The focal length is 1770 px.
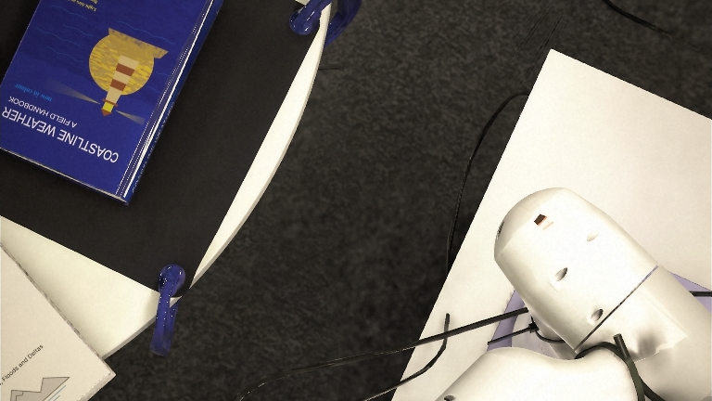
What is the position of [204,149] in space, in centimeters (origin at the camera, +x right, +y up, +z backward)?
(-17.3, 5.8, -202.3)

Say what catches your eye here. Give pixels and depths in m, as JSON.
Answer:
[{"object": "blue clamp", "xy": [305, 19], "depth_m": 2.026}]

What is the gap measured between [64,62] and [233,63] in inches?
7.55

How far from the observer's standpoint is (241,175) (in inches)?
79.39

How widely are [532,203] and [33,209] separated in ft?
2.229

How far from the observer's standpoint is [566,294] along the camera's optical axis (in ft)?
5.104

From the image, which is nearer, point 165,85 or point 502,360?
point 502,360

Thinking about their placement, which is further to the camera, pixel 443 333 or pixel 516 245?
pixel 443 333

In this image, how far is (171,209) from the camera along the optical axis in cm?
201.1

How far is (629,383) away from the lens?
60.00 inches

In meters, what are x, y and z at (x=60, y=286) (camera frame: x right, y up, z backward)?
(-0.333, -0.097, -1.998)

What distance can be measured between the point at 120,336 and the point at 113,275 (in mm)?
70

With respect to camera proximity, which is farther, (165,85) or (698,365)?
(165,85)

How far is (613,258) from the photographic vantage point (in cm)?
155.5

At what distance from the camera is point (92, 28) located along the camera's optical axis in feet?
6.602

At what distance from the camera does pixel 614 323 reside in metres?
1.545

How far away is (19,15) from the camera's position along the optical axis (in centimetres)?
205.8

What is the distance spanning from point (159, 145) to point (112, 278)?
16.2 cm
